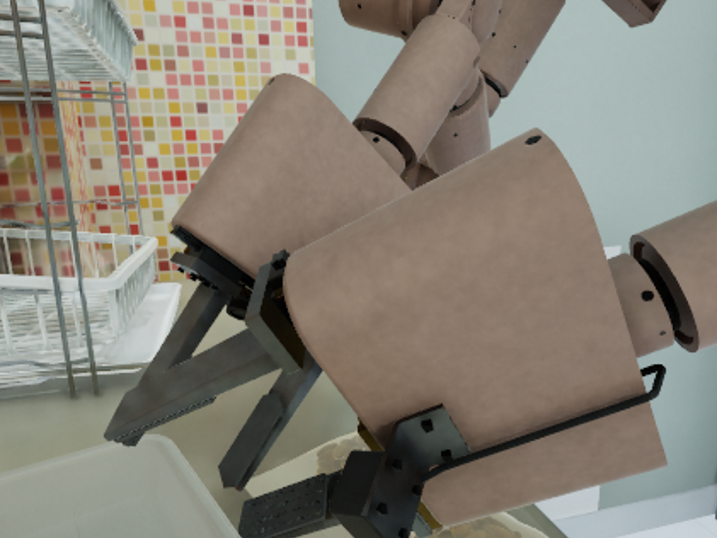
> What's the distance from my viewpoint to the white dish drying rack seen at (86, 28)?
about 520 mm
> Who's farther from the camera here, point (545, 280) or point (288, 140)?
point (288, 140)
> Please tell me the depth of point (329, 169) as seen from the camera.
about 269 mm
> Point (659, 280): how much farther than point (540, 186)?
about 30 mm
> Which of point (583, 479) and point (103, 68) is the camera farther from?
point (103, 68)
> Between point (329, 169) and the white dish drying rack seen at (86, 28), how far is it?
about 402 mm
